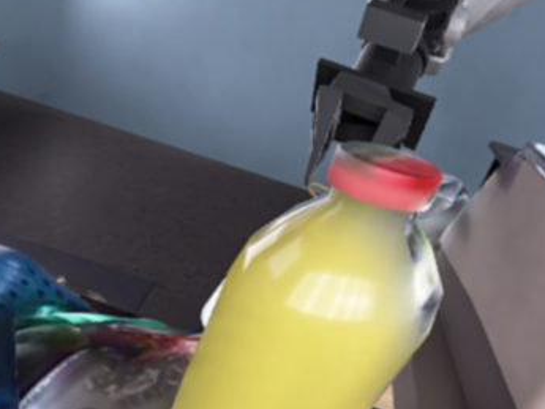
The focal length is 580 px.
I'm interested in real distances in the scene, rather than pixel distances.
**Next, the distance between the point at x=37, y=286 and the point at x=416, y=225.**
312 mm.

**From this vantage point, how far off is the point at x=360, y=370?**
229 mm.

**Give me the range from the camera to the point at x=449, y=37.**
566 mm.

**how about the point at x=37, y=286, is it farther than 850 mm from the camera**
No.

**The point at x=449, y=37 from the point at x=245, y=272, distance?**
422 mm.

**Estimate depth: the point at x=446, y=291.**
541 mm.

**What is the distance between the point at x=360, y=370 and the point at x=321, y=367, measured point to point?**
17 mm.

